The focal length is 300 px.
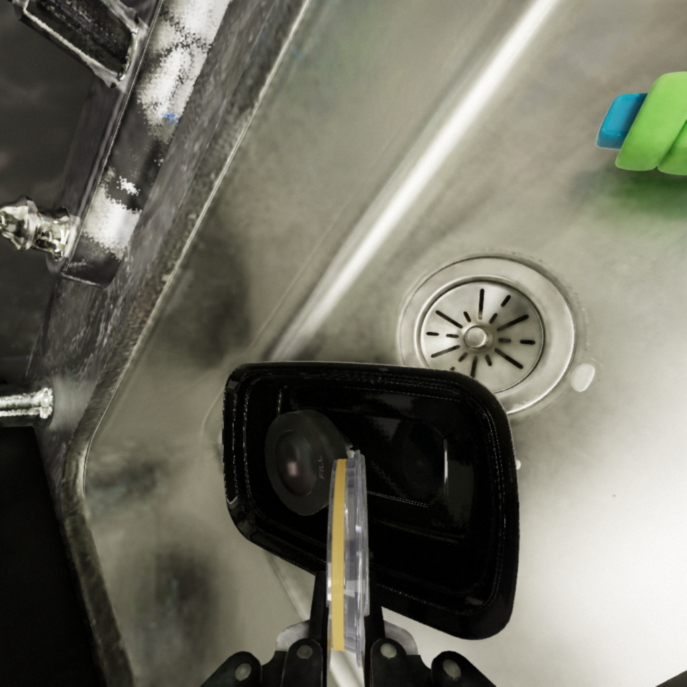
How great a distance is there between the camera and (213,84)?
0.139m

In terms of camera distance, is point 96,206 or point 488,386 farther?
point 488,386

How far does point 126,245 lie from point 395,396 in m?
0.204

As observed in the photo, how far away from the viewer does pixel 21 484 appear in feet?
0.693

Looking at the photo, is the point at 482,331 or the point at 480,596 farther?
the point at 482,331

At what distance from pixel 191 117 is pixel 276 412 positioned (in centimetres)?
22.9

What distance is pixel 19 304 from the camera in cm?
23.0

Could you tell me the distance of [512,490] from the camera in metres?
0.153

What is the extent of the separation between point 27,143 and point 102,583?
0.280m

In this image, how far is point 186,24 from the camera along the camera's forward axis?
0.131 metres

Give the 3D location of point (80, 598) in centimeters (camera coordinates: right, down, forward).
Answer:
(-16.6, 16.1, 18.8)

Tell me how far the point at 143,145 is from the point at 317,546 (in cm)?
28.0

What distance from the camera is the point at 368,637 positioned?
107mm

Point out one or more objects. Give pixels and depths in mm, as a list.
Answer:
- clear round lid (340, 535): 127 mm
- sink strainer (488, 333): 231 mm
- black lid (292, 445): 247 mm

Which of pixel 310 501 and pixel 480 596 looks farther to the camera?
pixel 310 501

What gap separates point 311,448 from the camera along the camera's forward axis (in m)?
0.228

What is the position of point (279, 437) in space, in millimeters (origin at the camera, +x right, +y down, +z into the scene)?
(-55, 81, 257)

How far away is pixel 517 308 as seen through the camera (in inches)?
8.31
